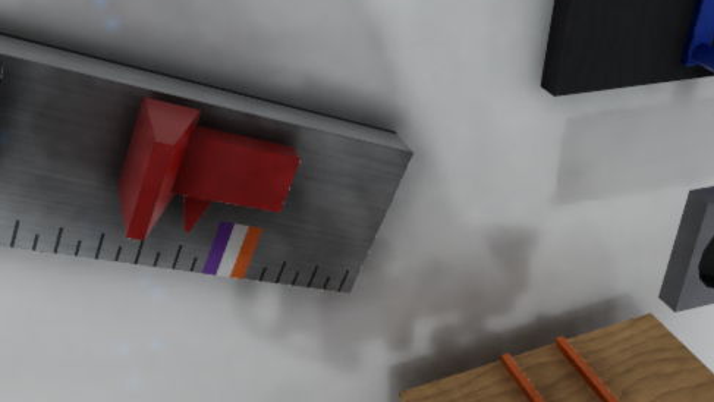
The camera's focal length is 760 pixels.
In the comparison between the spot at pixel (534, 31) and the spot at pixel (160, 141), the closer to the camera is the spot at pixel (160, 141).
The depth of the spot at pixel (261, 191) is 19.0 cm.
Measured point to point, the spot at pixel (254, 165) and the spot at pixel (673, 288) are 10.8 cm apart.
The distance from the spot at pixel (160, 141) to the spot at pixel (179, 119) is 1.6 cm.
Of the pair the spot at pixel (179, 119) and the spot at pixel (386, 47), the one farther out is the spot at pixel (386, 47).
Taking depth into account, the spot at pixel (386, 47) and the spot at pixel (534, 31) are 4.5 cm apart.
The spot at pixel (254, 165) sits 18.6 cm from the camera.
